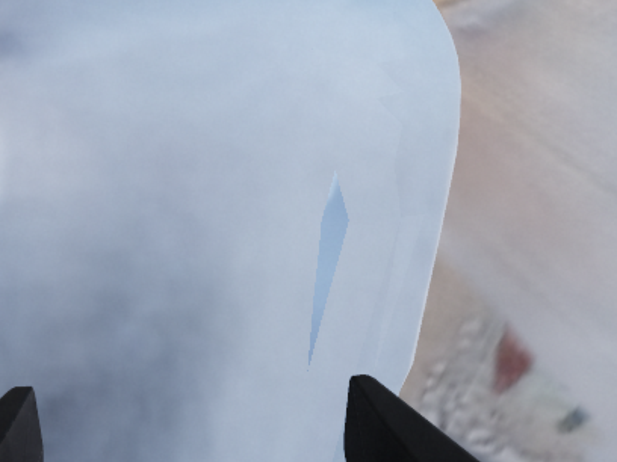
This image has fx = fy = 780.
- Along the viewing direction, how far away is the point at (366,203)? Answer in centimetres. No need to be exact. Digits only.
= 16
